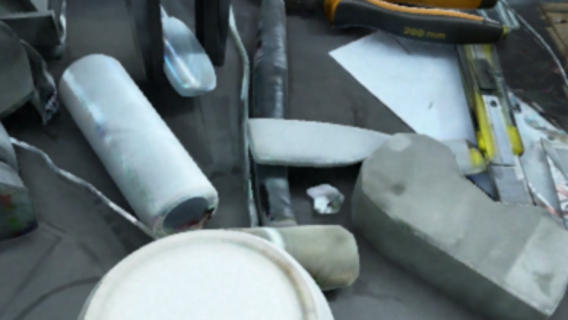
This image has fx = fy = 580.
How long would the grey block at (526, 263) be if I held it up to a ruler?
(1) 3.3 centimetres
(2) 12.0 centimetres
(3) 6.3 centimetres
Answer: (2) 12.0 centimetres
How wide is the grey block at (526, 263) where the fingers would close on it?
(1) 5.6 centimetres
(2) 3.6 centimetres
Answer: (1) 5.6 centimetres
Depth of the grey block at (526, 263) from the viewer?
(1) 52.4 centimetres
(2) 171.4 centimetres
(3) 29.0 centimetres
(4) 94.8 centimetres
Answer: (3) 29.0 centimetres
